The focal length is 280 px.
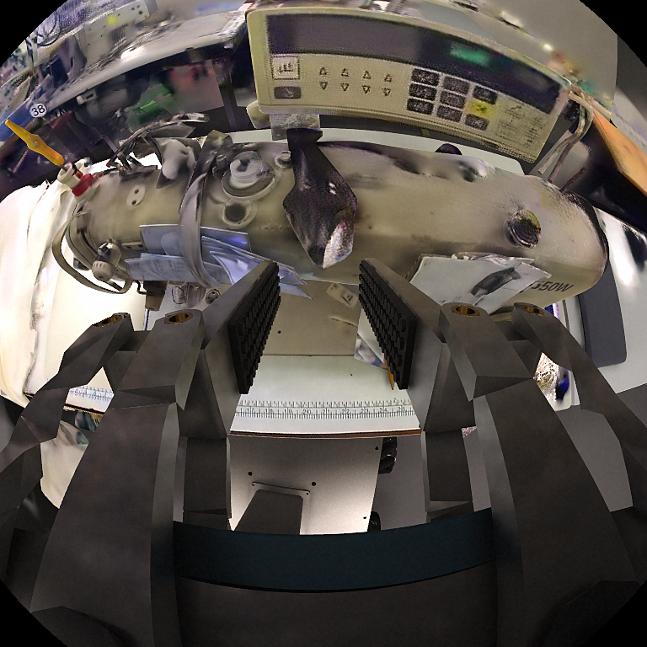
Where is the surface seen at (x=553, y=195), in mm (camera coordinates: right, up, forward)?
(199, 110, 171)

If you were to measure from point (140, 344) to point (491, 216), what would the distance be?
0.705 ft

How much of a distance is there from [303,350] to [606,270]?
0.68 meters

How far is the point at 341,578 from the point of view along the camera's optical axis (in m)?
0.01

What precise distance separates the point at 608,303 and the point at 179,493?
5.214 ft

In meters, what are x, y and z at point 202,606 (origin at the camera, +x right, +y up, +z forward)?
(-0.008, -0.020, 0.011)

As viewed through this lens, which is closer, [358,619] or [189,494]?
[358,619]

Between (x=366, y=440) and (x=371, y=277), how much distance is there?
754 millimetres

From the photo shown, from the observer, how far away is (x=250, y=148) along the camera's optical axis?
0.17 meters

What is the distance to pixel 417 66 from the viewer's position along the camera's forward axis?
0.12 m

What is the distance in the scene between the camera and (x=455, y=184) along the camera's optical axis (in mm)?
171

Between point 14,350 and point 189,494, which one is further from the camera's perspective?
point 14,350

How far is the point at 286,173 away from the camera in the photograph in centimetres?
16.9

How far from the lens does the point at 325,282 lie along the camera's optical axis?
39.9 cm

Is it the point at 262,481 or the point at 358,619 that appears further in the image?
the point at 262,481

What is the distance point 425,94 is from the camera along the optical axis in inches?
5.68

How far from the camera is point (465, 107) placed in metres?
0.15
